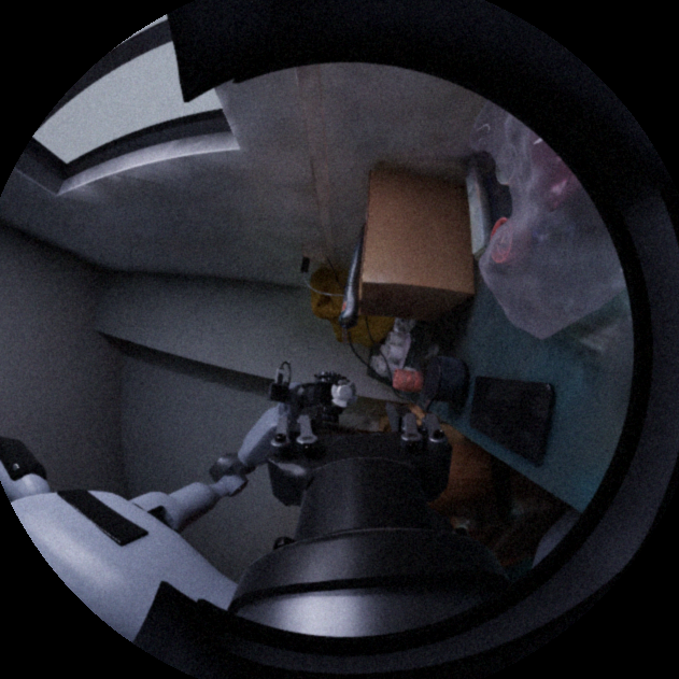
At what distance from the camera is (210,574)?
196 millimetres

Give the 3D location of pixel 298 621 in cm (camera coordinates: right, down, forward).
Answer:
(-0.6, 4.3, 2.1)

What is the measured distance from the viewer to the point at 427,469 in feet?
0.318

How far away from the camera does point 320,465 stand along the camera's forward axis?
0.103 metres

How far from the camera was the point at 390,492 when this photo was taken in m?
0.065

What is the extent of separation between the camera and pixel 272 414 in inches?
25.09

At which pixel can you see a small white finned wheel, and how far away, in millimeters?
(345,399), 373 millimeters

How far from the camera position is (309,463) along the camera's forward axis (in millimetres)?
105

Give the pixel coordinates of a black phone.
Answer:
(531, 408)

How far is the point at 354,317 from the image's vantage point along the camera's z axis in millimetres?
485

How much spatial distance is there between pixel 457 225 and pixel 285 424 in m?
0.412

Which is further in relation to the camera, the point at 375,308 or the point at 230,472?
the point at 230,472

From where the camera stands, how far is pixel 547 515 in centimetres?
47.6

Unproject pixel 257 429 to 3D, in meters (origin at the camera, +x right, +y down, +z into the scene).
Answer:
(-0.220, 0.243, 0.630)

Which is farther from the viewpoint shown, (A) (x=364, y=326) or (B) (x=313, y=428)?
(A) (x=364, y=326)

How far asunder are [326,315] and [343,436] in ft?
2.812

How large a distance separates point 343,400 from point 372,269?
0.204m

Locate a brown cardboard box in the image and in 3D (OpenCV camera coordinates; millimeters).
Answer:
[421,231], at (134, -176, 375)

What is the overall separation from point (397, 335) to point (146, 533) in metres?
0.856

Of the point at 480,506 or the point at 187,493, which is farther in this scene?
the point at 480,506
